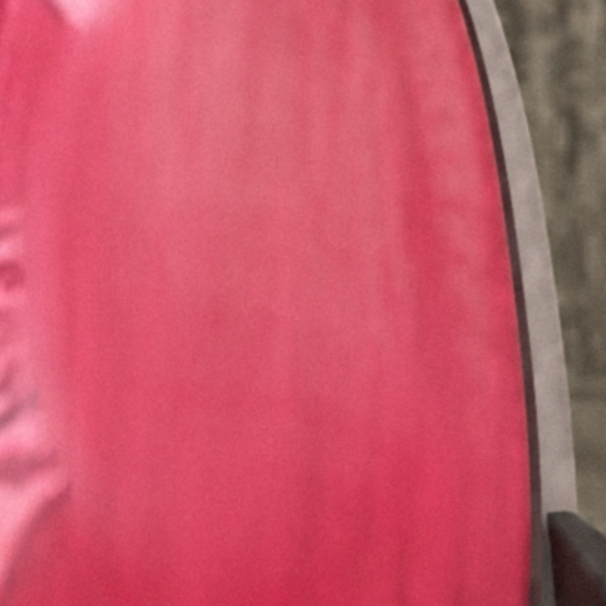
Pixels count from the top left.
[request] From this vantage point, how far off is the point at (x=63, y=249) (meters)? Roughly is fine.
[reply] 0.11 meters
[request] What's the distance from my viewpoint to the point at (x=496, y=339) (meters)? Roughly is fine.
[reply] 0.11 meters
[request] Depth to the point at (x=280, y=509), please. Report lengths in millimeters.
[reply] 101 millimeters
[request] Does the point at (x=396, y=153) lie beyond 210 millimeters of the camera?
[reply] no
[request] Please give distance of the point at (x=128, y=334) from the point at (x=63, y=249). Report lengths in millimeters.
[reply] 11 millimeters
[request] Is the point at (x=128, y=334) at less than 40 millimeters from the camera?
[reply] no
